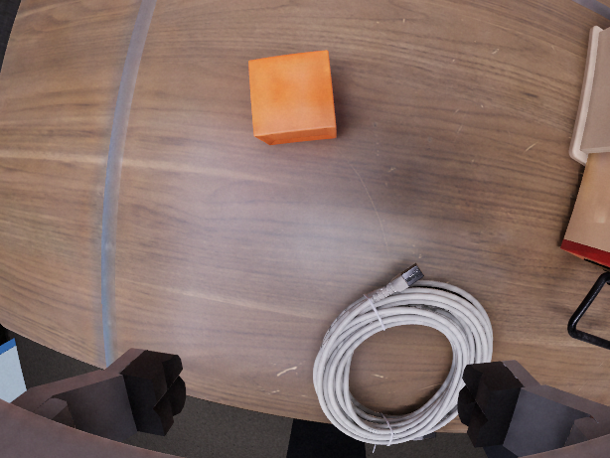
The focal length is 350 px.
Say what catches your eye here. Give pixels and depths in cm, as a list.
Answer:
- orange block (287, 106): 21.6 cm
- white ethernet cable (437, 312): 25.9 cm

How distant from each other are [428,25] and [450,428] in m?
0.378

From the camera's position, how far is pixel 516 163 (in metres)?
0.255

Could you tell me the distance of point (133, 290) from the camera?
0.300 m

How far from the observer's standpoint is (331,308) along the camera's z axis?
28.5 centimetres

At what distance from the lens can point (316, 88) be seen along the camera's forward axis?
0.699 feet

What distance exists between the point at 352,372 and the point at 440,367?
0.267ft

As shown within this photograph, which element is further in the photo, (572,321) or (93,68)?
(93,68)

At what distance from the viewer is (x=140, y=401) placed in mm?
72

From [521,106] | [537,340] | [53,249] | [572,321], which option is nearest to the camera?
[572,321]

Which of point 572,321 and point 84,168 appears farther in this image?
point 84,168

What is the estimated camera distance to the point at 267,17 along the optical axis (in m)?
0.259

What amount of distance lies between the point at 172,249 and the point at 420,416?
10.41 inches

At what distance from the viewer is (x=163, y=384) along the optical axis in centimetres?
7.7

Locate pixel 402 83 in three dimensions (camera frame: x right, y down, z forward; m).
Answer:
(0.077, -0.117, 0.257)

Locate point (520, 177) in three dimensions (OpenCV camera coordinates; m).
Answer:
(0.181, -0.046, 0.256)

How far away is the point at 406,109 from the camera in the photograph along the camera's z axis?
259 millimetres

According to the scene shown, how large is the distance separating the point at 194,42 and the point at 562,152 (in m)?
0.339
